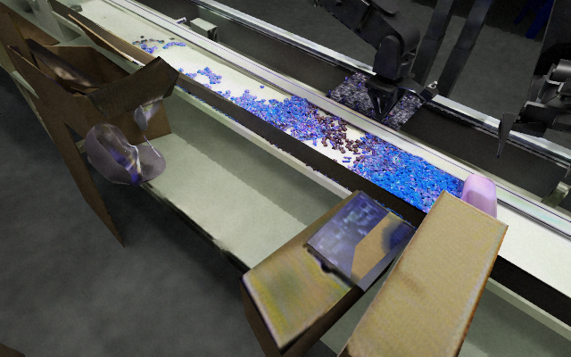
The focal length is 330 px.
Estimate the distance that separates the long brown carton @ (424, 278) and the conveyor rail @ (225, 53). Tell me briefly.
Around 85.4 cm.
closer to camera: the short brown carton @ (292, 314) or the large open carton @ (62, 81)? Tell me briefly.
the short brown carton
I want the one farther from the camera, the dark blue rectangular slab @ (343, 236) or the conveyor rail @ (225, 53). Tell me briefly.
My answer is the conveyor rail.
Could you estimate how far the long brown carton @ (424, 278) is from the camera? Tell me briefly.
Estimated at 40.6 cm.
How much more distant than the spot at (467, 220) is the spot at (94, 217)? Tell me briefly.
Looks like 106.2 cm.
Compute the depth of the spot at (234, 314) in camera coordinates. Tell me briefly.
Close to 126.3 cm.
